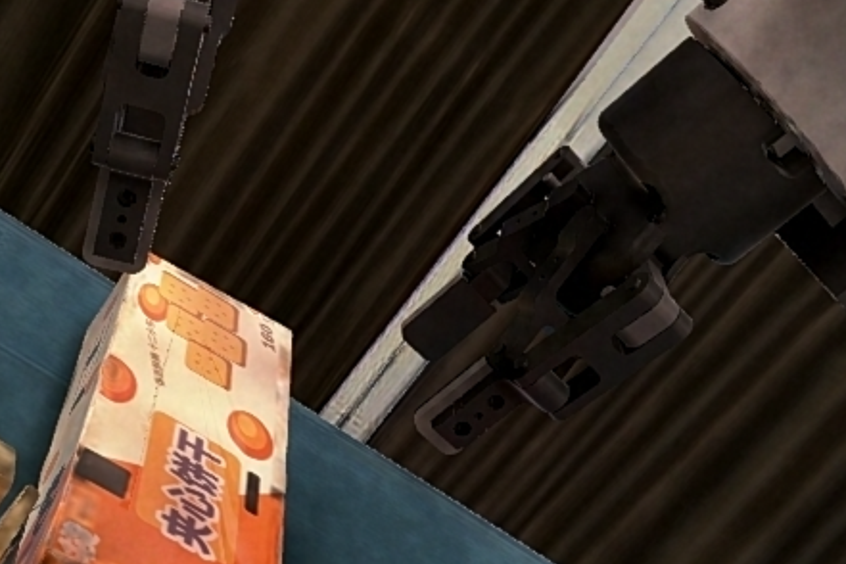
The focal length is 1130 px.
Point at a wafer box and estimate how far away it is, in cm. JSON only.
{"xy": [175, 534], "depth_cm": 39.2}
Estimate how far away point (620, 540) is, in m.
0.91
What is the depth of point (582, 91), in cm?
91.7
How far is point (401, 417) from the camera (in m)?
0.99
